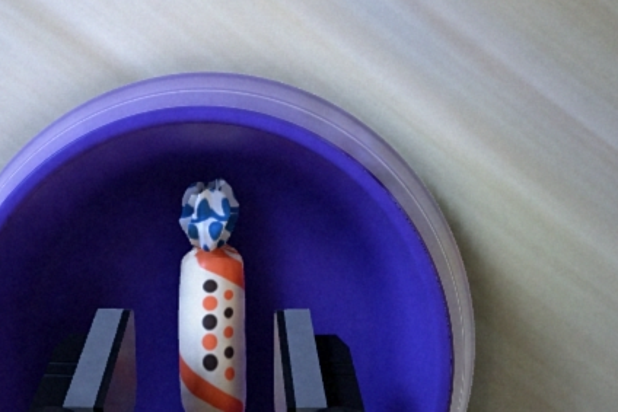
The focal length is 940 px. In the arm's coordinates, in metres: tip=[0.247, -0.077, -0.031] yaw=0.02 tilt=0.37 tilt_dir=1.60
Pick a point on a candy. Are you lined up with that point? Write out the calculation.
Candy: at (214, 377)
Spot straight below the gripper: (206, 357)
Error right in the picture ≈ 0.002 m
Error up in the picture ≈ -0.004 m
Picture right, in the arm's axes = (cos(yaw), sin(yaw)) = (cos(0.02), sin(0.02)) = (1.000, 0.020)
Picture up, in the arm's axes = (-sin(yaw), cos(yaw)) = (-0.020, 1.000)
Move = error right × picture right + error up × picture up = 0.002 × (1.000, 0.020) + (-0.004) × (-0.020, 1.000) = (0.002, -0.004) m
New position = tip + move = (0.247, -0.077) + (0.002, -0.004) = (0.249, -0.081) m
Distance to move = √(0.002² + (-0.004)²) = 0.004 m
Lined up (within 0.02 m)? 0.004 < 0.02, so yes
